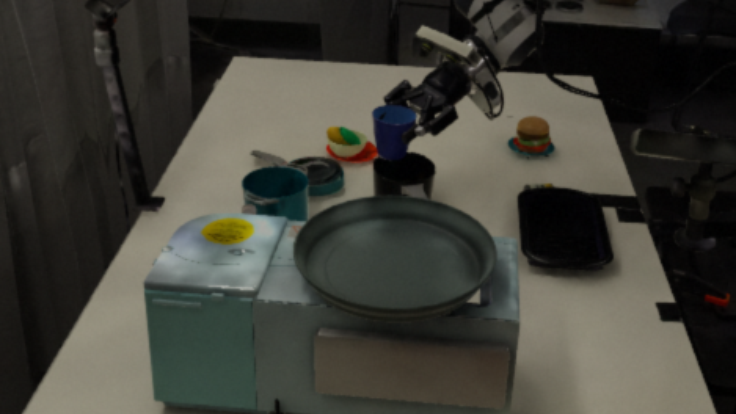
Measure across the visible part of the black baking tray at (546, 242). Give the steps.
Physical size ≈ 15.4 cm
Edges: (519, 228), (606, 228)
Size in pixels = 606 - 519 = 87 px
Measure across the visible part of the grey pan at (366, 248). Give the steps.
Physical size ≈ 24.7 cm
Edges: (293, 259), (495, 259)
Size in pixels = 495 - 293 = 202 px
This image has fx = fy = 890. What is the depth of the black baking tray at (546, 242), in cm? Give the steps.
Depth = focal length * physical size / size in pixels = 890 * 15.4 / 87 = 157.5 cm
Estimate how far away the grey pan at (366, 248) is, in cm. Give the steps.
Depth = focal length * physical size / size in pixels = 890 * 24.7 / 202 = 108.8 cm
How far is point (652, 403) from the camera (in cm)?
121.6
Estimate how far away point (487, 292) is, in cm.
111.2
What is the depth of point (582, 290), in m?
1.442
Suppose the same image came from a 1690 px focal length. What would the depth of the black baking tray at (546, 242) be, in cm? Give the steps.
Depth = focal length * physical size / size in pixels = 1690 * 15.4 / 87 = 299.1 cm
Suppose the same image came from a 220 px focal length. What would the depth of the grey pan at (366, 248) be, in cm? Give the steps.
Depth = focal length * physical size / size in pixels = 220 * 24.7 / 202 = 26.9 cm
